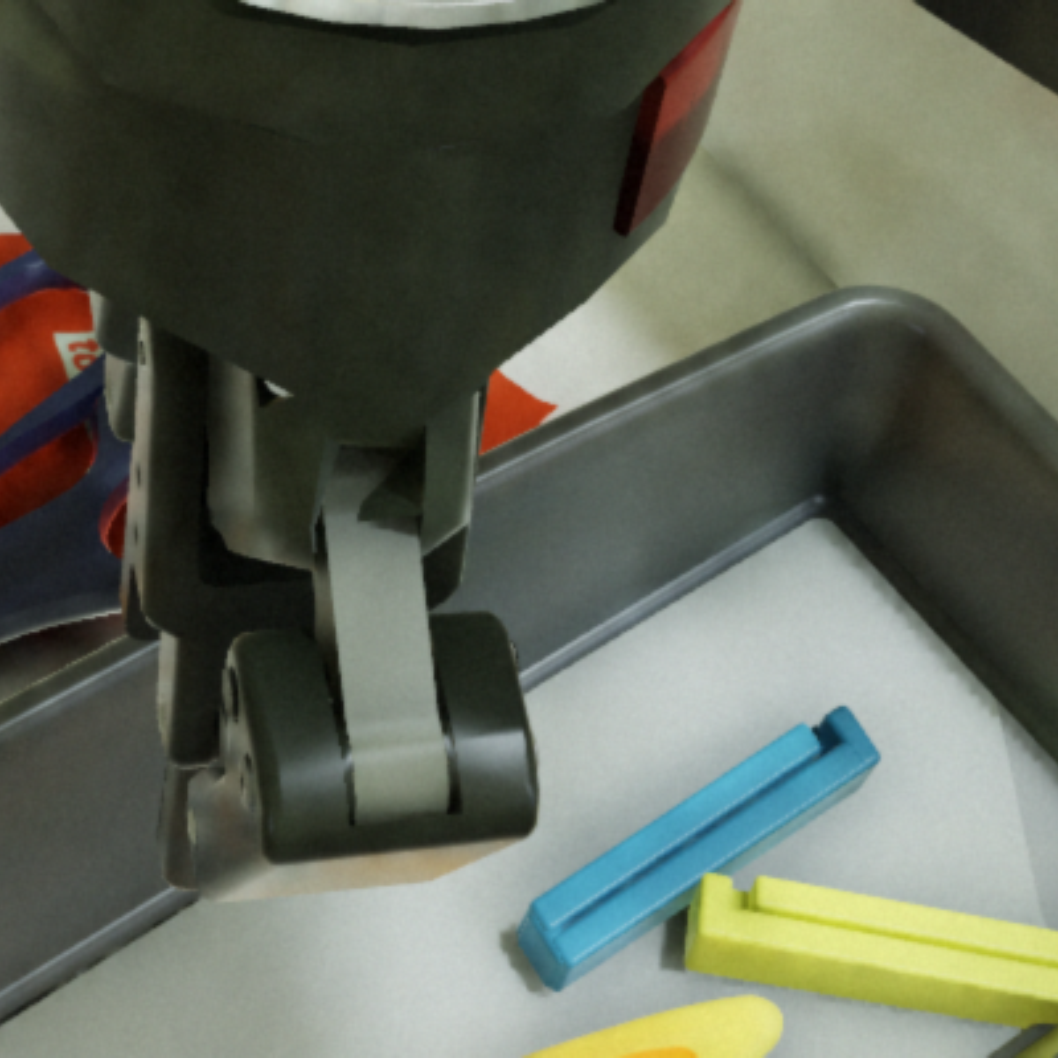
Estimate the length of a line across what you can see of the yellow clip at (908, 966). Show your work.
Actual size ~ 1.5 cm
Edge pixels: (901, 1007), (919, 905)
Size in the image = sqrt((919 - 901)**2 + (1007 - 905)**2) = 104 px
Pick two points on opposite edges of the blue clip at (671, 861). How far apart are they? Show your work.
Actual size ~ 6.0 cm
Edge pixels: (529, 957), (865, 732)
Size in the image = sqrt((865 - 529)**2 + (957 - 732)**2) = 404 px
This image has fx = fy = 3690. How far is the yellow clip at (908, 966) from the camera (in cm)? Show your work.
Distance from the camera = focal length * actual size / size in the image = 3690 * 1.5 / 104 = 53.2 cm
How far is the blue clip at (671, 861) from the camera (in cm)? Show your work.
Distance from the camera = focal length * actual size / size in the image = 3690 * 6.0 / 404 = 54.8 cm
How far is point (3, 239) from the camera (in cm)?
58.5
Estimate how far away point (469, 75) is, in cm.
30.4
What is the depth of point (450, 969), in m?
0.516
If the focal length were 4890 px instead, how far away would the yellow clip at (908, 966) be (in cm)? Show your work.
Distance from the camera = focal length * actual size / size in the image = 4890 * 1.5 / 104 = 70.5 cm
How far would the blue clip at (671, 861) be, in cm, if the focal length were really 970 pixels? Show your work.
Distance from the camera = focal length * actual size / size in the image = 970 * 6.0 / 404 = 14.4 cm
